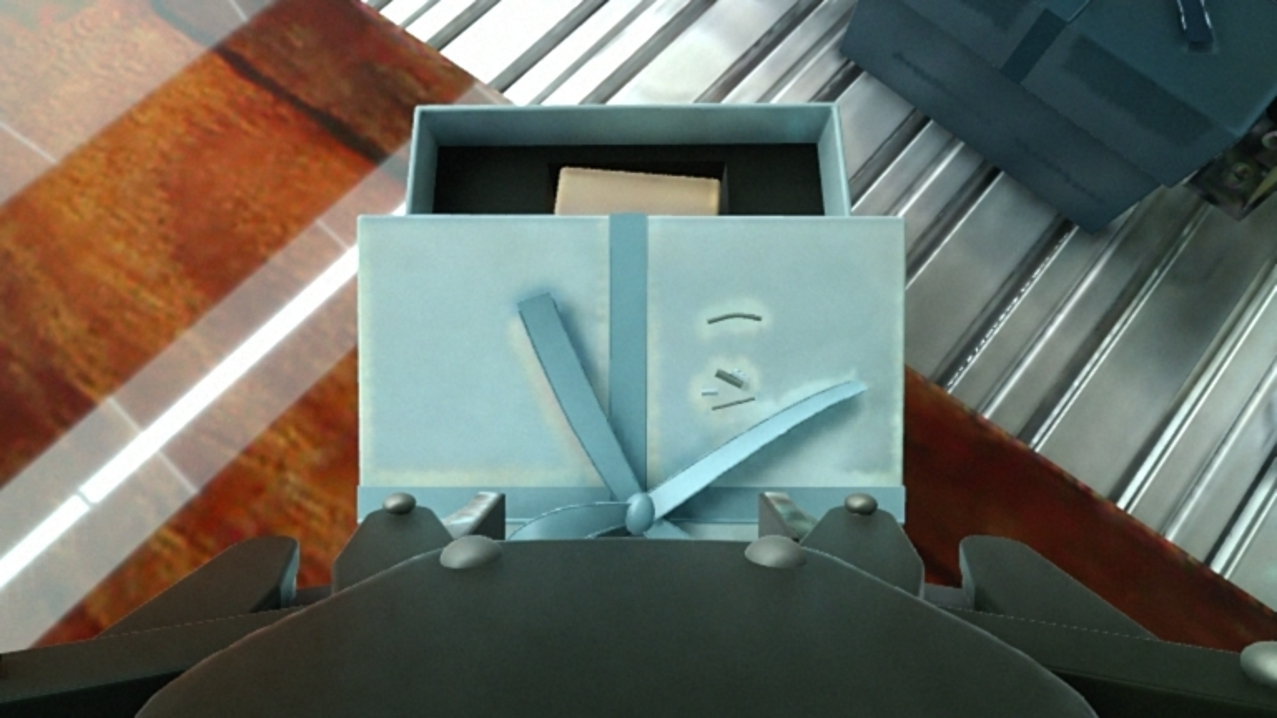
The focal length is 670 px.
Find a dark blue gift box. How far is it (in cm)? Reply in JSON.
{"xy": [892, 50], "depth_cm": 30.3}
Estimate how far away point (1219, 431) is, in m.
0.272
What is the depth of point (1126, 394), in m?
0.277
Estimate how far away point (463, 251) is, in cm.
18.1
